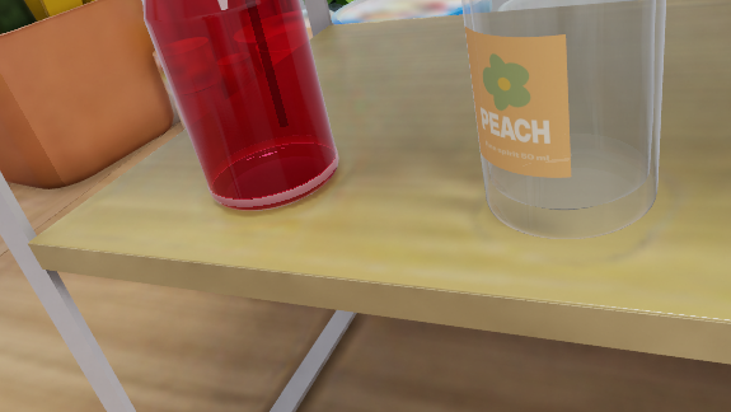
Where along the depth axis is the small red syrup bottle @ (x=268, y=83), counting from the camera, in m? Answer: About 0.162 metres
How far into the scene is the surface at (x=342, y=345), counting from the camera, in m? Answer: About 0.378 metres
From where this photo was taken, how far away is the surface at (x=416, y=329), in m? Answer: About 0.376 metres
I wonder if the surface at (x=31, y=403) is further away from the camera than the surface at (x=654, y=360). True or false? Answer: True
